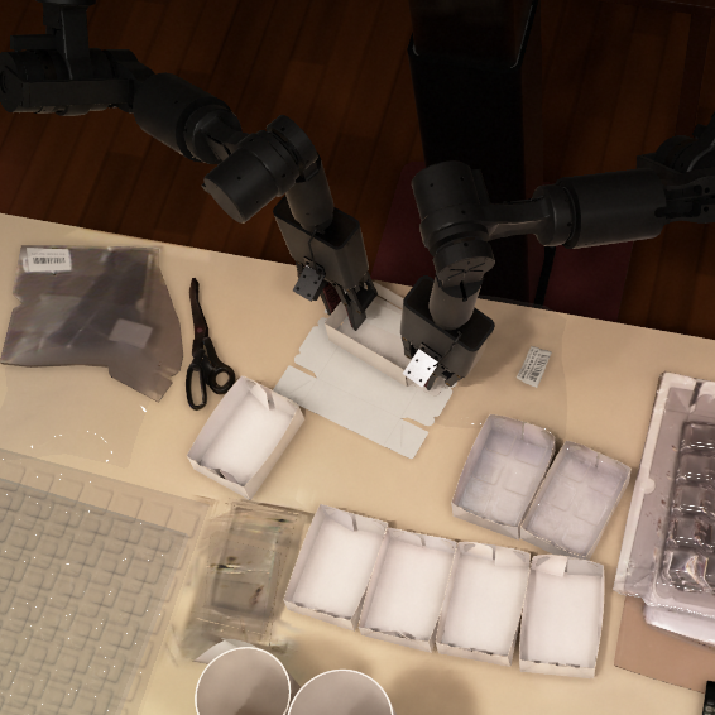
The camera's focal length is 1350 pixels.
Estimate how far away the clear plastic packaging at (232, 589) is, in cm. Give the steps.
True size ~ 7.9 cm
Edge pixels: (205, 585), (275, 596)
Size in pixels = sqrt((275 - 205)**2 + (596 - 585)**2) = 71 px
Distance from the camera = focal length * true size / size in pixels = 1350 * 7.9 / 71 = 150.2 cm
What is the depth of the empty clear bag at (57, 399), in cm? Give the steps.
True size ~ 18.1 cm
Edge pixels: (5, 396), (147, 405)
Size in pixels = sqrt((147 - 5)**2 + (405 - 396)**2) = 142 px
Distance from the camera = focal length * true size / size in pixels = 1350 * 18.1 / 142 = 172.1 cm
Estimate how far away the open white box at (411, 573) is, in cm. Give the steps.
True size ~ 12.5 cm
Edge pixels: (394, 642), (421, 534)
Size in pixels = sqrt((421 - 394)**2 + (642 - 534)**2) = 111 px
Distance from the camera = focal length * true size / size in pixels = 1350 * 12.5 / 111 = 152.0 cm
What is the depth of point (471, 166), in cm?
203.6
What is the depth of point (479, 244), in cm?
128.0
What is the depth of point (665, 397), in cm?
162.3
